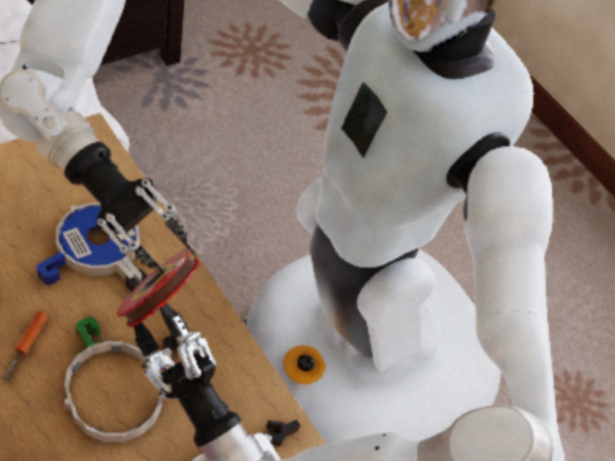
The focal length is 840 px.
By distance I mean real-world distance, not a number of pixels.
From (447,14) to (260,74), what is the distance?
1.81 metres

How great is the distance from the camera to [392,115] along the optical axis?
111.9cm

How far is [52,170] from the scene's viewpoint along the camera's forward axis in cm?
154.4

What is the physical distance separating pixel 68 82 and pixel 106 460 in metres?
0.55

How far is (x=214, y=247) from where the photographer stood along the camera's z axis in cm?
233.3

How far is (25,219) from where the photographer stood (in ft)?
4.82

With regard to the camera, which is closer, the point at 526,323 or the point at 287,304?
the point at 526,323

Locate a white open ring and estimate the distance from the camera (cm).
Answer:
[82, 324], 133.8 cm

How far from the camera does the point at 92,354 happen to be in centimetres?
133.4

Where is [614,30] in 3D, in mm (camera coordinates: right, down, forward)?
(916, -595, 2538)

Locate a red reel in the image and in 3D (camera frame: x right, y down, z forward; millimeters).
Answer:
(154,301), at (-189, 88, 1042)

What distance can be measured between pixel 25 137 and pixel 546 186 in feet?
2.25

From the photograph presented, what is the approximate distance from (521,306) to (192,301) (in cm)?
62.3

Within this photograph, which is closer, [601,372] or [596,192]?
[601,372]

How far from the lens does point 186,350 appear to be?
3.543 feet

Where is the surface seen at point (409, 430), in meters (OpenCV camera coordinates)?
(0.223, 0.436, 1.806)

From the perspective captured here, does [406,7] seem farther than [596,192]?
No

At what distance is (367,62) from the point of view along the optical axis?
45.10 inches

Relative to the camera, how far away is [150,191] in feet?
3.64
